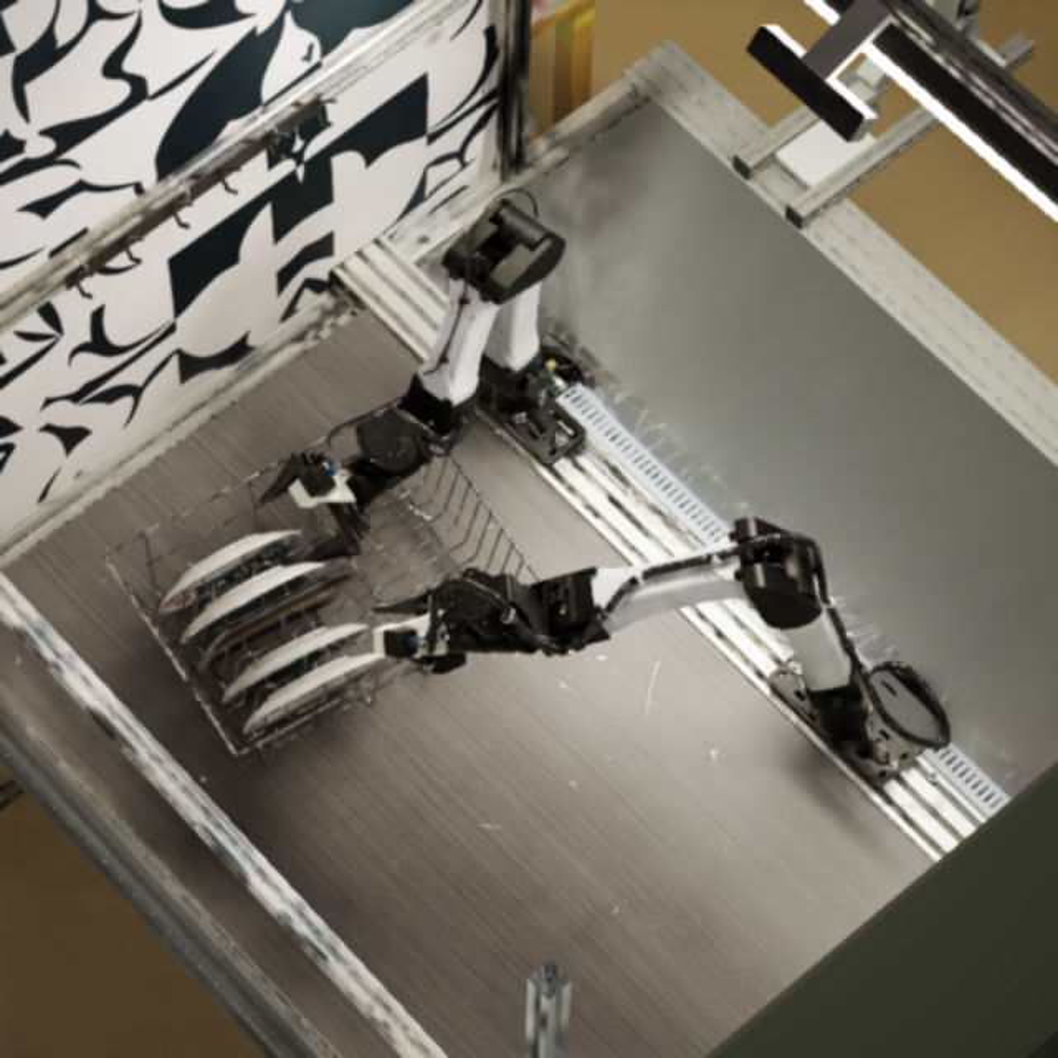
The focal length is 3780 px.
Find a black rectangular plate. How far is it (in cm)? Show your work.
Pixel: (336, 584)
Opposite edges: (203, 654), (357, 573)
Apparent span = √((357 - 203)² + (654 - 573)²) = 174 px
Physical span ≈ 21.2 cm
Depth = focal length · physical span / apparent span = 3780 · 21.2 / 174 = 460.6 cm
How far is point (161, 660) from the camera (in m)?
4.746
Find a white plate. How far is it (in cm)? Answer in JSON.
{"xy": [321, 676], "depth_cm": 453.3}
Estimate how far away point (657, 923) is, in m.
4.577
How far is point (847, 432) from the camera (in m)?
4.925
